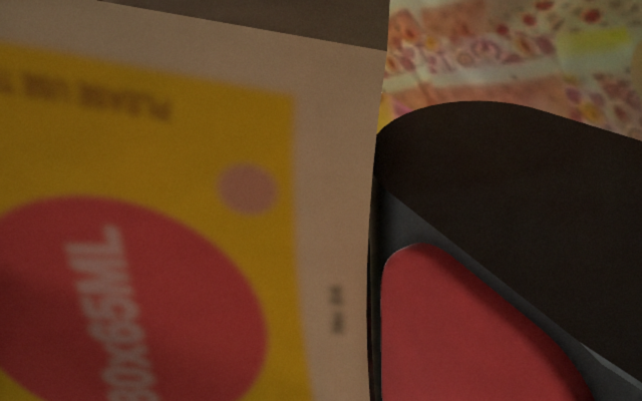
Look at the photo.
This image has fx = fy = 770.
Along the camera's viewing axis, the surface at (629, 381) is 58 millimeters out.
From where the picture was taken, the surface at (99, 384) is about 97 millimeters away.
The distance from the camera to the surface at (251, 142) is 76 millimeters.
